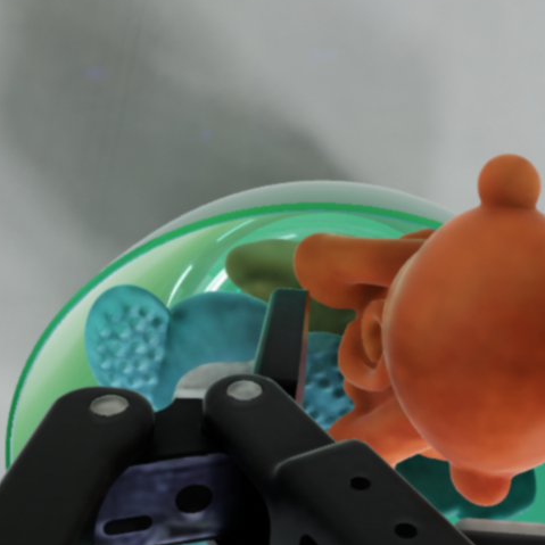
Ranking the surface at column 421, row 533 and the orange toy at column 470, row 390 by depth, the farther comes out as the orange toy at column 470, row 390.
Ranking the surface at column 267, row 328 and the surface at column 307, row 77 by depth, the farther comes out as the surface at column 307, row 77.
Ranking the surface at column 213, row 369 and the surface at column 343, row 449 by depth, the farther comes out as the surface at column 213, row 369.
Ranking the surface at column 110, row 122 and the surface at column 275, row 393 by depth, the farther comes out as the surface at column 110, row 122.
Taking depth into account, the orange toy at column 470, row 390 and the surface at column 267, row 328 are 0.035 m apart.
